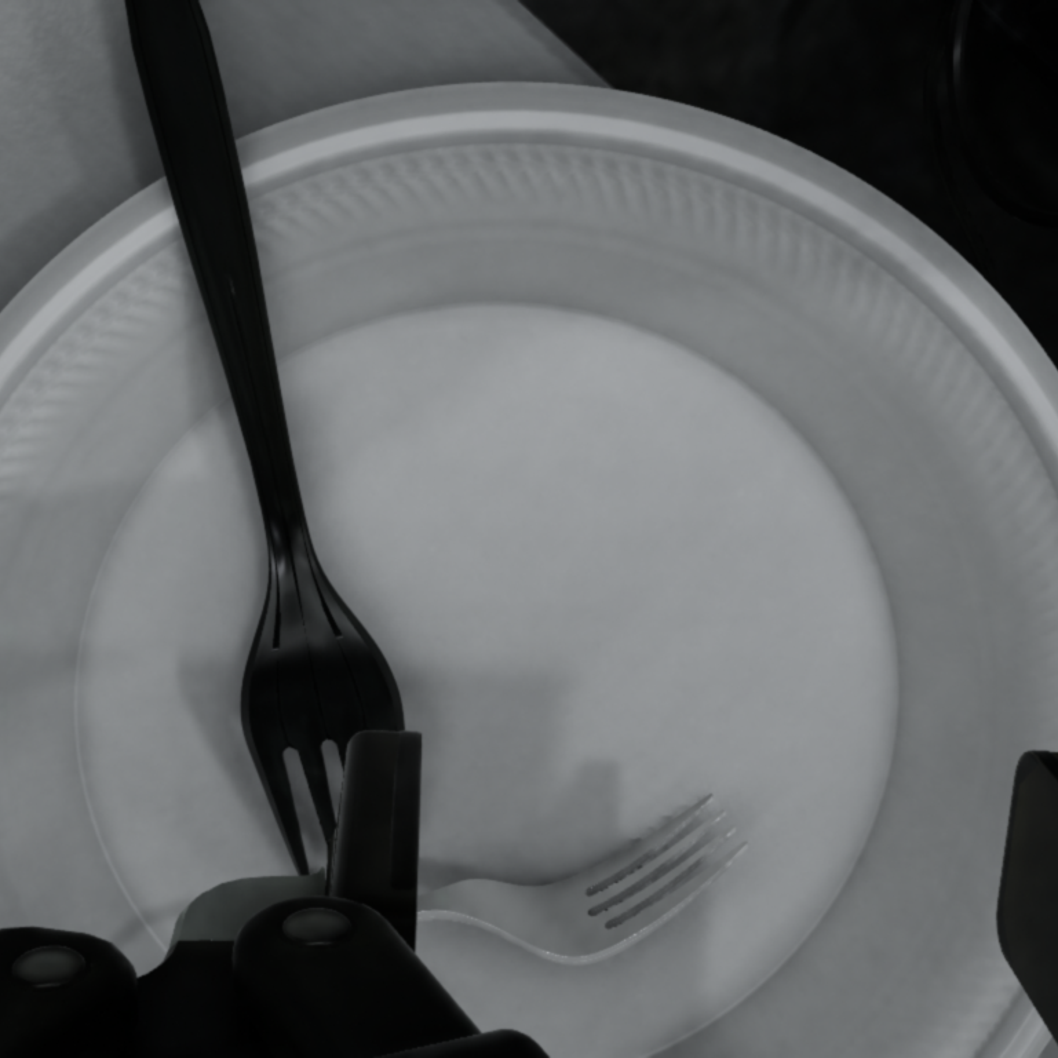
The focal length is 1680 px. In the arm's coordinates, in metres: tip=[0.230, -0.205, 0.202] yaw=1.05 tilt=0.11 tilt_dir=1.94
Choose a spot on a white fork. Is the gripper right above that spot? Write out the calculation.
White fork: pixel (569, 929)
Going straight down, the gripper lands at: (542, 531)
Error right in the image ≈ 0.006 m
Error up in the image ≈ -0.070 m
Image right, in the arm's axes = (cos(yaw), sin(yaw)) = (cos(1.05), sin(1.05)) = (0.498, 0.867)
Image up, in the arm's axes = (-sin(yaw), cos(yaw)) = (-0.867, 0.498)
Move = error right × image right + error up × image up = 0.006 × (0.498, 0.867) + (-0.070) × (-0.867, 0.498) = (0.064, -0.030) m
New position = tip + move = (0.230, -0.205) + (0.064, -0.030) = (0.294, -0.235) m
Length of the move = √(0.064² + (-0.030)²) = 0.071 m
Lined up (within 0.02 m)? 0.071 ≥ 0.02, so no
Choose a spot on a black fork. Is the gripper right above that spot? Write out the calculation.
Black fork: pixel (317, 675)
Going straight down, the gripper lands at: (542, 531)
Error right in the image ≈ -0.041 m
Error up in the image ≈ -0.020 m
Image right, in the arm's axes = (cos(yaw), sin(yaw)) = (cos(1.05), sin(1.05)) = (0.498, 0.867)
Image up, in the arm's axes = (-sin(yaw), cos(yaw)) = (-0.867, 0.498)
Move = error right × image right + error up × image up = -0.041 × (0.498, 0.867) + (-0.020) × (-0.867, 0.498) = (-0.003, -0.046) m
New position = tip + move = (0.230, -0.205) + (-0.003, -0.046) = (0.227, -0.251) m
Length of the move = √((-0.003)² + (-0.046)²) = 0.046 m
Lined up (within 0.02 m)? 0.046 ≥ 0.02, so no
